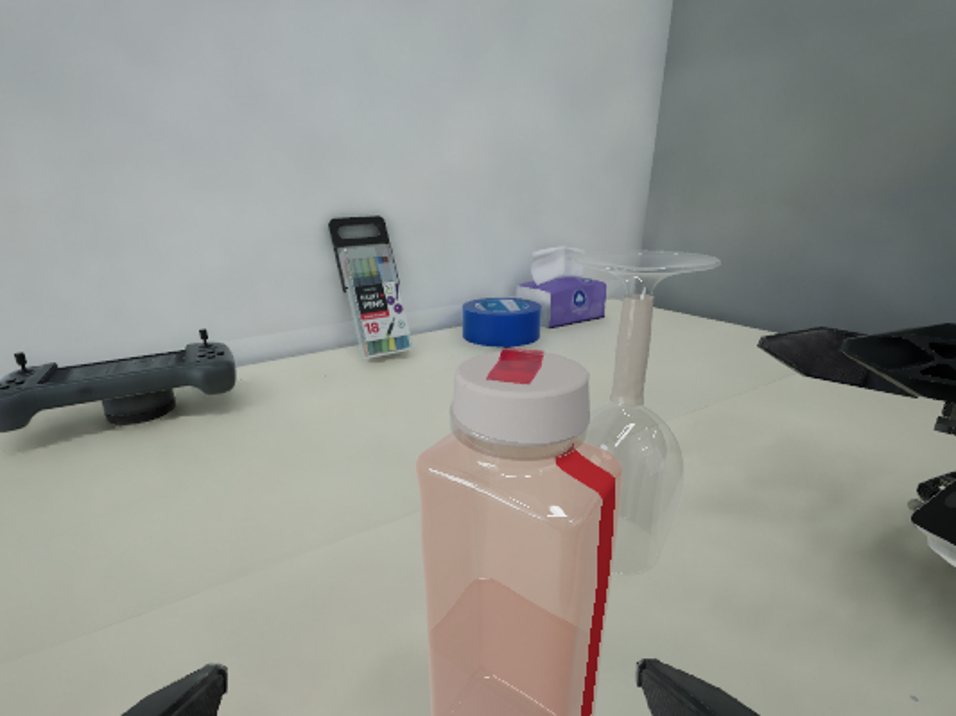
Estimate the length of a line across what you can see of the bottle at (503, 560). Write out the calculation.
True size ≈ 6.0 cm
Edge pixels: (421, 560), (612, 560)
Size in pixels = 612 - 421 = 191 px
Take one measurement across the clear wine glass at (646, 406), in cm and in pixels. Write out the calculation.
True size ≈ 18.1 cm
Edge pixels: (646, 251), (646, 572)
Size in pixels = 572 - 251 = 321 px
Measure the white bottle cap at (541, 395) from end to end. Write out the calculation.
True size ≈ 3.7 cm
Edge pixels: (454, 395), (590, 395)
Size in pixels = 590 - 454 = 136 px
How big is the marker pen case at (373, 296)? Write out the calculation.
True size ≈ 19.9 cm
Edge pixels: (354, 217), (387, 355)
Size in pixels = sqrt((387 - 354)^2 + (355 - 217)^2) = 142 px
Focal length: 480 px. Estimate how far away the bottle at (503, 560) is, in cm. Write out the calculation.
Distance from the camera = focal length * true size / size in pixels = 480 * 6.0 / 191 = 15.1 cm
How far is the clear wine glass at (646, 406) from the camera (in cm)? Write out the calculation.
Distance from the camera = focal length * true size / size in pixels = 480 * 18.1 / 321 = 27.1 cm
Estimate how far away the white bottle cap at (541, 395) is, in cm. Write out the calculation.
Distance from the camera = focal length * true size / size in pixels = 480 * 3.7 / 136 = 13.1 cm
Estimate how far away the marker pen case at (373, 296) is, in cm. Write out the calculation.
Distance from the camera = focal length * true size / size in pixels = 480 * 19.9 / 142 = 67.3 cm
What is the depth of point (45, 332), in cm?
54.3
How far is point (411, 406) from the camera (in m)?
0.508
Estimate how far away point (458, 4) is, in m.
0.662
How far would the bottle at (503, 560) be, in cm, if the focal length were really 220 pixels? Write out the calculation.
Distance from the camera = focal length * true size / size in pixels = 220 * 6.0 / 191 = 6.9 cm
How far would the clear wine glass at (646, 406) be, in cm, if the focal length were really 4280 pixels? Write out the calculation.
Distance from the camera = focal length * true size / size in pixels = 4280 * 18.1 / 321 = 241.3 cm
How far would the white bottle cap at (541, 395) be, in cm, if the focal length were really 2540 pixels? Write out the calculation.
Distance from the camera = focal length * true size / size in pixels = 2540 * 3.7 / 136 = 69.1 cm
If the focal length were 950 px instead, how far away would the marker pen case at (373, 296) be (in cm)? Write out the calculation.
Distance from the camera = focal length * true size / size in pixels = 950 * 19.9 / 142 = 133.1 cm
